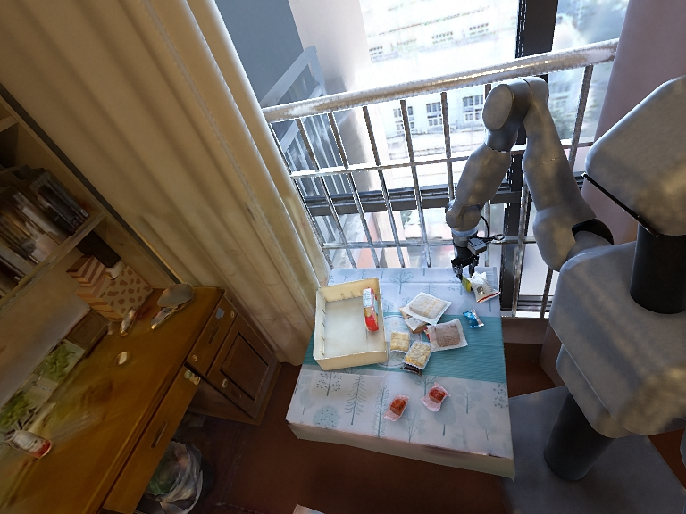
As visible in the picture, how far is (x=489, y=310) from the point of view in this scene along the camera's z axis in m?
1.20

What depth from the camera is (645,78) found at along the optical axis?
0.69 m

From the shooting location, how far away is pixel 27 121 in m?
1.17

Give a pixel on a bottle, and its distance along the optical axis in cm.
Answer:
(38, 449), 116.8 cm

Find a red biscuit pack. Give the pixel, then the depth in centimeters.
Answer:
(372, 305), 126.7 centimeters

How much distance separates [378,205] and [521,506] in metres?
1.15

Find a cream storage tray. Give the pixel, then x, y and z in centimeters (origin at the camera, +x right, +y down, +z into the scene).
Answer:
(352, 345), at (3.4, 32.0, 124.3)

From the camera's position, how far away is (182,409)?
134.6cm

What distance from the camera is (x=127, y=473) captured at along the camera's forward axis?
1.13m

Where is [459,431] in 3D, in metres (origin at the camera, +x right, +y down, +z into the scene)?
(0.326, 0.488, 0.964)

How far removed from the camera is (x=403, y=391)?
1083mm

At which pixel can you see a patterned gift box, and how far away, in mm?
(112, 301), 1503 mm

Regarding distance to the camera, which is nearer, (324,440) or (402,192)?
(324,440)

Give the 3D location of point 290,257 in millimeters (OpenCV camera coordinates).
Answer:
(-192, 2, 1266)

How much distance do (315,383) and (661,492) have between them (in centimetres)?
112.6

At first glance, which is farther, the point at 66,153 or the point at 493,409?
the point at 66,153

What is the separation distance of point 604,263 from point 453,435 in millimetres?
611

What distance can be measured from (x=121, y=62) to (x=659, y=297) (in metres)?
1.24

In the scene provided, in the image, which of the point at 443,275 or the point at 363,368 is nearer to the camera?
the point at 363,368

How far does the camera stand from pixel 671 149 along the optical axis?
0.38 m

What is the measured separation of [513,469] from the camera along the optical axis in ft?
3.06
